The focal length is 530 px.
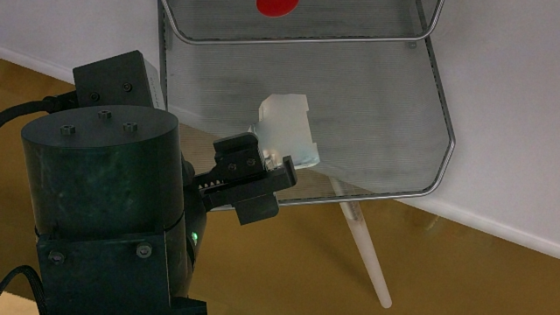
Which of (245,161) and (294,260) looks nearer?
(245,161)

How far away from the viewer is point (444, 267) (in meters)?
1.26

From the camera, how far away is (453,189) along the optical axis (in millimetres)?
549

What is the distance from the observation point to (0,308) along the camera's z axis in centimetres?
47.4

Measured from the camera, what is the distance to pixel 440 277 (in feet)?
4.11

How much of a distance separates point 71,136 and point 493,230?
46.5cm

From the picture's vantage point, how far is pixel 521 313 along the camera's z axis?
4.084 feet

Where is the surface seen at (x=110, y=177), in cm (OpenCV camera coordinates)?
(-6.2, 0.7, 19.4)

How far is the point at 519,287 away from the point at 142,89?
1.22 meters

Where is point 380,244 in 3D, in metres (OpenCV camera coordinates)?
(0.239, 0.208, 1.262)

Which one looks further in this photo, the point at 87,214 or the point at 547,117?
the point at 547,117

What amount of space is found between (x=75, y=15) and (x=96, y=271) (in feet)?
1.46

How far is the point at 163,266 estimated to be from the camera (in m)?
0.20

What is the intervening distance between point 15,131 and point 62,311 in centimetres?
118.6

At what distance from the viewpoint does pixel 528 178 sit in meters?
0.56

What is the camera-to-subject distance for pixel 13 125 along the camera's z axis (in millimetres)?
1253

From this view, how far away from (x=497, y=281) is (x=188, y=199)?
3.776 ft

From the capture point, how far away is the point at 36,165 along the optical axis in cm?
19.7

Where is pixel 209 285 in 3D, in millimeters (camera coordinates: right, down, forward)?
(-157, 286, 1177)

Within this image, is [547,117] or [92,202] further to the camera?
[547,117]

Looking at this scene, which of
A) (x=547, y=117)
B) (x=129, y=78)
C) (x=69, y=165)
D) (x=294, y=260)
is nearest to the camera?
(x=69, y=165)

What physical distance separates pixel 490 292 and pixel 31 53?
1.12 meters

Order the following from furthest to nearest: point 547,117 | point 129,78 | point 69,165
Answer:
1. point 547,117
2. point 129,78
3. point 69,165
